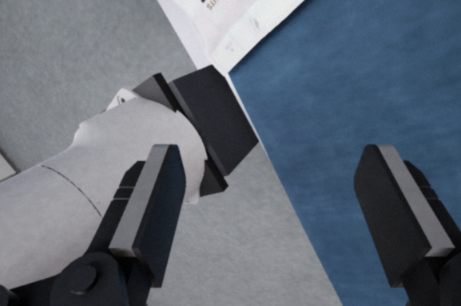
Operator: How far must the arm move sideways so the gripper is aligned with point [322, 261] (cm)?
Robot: Looks like 8.7 centimetres to the right.
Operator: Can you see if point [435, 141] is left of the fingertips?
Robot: Nope.
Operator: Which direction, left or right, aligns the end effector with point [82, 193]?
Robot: left
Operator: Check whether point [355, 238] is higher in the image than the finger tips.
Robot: Nope.
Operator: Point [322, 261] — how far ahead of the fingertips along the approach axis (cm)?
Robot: Something like 10.0 centimetres.
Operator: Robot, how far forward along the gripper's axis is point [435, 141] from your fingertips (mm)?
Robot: About 110 millimetres.
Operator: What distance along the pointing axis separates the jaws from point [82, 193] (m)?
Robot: I'd say 0.084 metres.
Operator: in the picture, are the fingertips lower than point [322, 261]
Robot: Nope.
